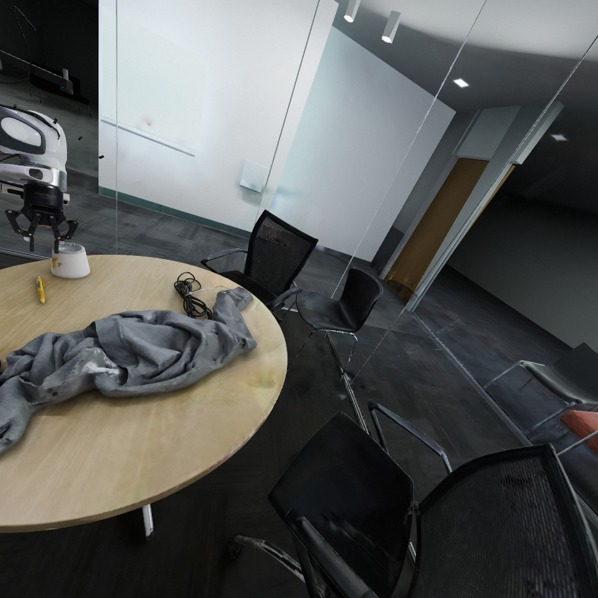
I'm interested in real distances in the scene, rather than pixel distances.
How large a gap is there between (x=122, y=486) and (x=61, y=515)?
0.08 meters

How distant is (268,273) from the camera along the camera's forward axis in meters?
1.74

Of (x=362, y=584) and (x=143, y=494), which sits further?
(x=362, y=584)

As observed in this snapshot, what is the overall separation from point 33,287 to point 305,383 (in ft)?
4.93

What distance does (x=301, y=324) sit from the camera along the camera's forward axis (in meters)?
2.40

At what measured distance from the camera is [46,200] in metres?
0.66

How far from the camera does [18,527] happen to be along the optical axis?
379 millimetres

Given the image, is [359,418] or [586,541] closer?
[586,541]

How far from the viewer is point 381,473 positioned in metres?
0.91

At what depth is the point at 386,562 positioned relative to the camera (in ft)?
2.29

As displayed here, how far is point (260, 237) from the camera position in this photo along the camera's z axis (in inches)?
65.84

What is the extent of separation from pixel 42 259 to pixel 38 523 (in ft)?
7.20

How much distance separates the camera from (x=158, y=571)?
87.2 centimetres

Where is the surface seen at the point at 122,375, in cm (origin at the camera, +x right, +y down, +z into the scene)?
(-40.4, 17.5, 56.7)

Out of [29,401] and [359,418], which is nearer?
[29,401]

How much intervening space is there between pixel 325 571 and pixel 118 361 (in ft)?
2.19

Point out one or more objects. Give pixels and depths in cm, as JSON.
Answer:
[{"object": "black coiled cable", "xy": [184, 294], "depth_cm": 90.3}, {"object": "white mug", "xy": [77, 258], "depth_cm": 79.9}, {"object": "chair", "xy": [272, 255], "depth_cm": 167.4}, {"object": "gray sweatshirt", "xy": [139, 337], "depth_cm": 61.3}]

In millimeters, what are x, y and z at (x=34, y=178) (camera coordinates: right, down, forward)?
(-664, -304, 620)
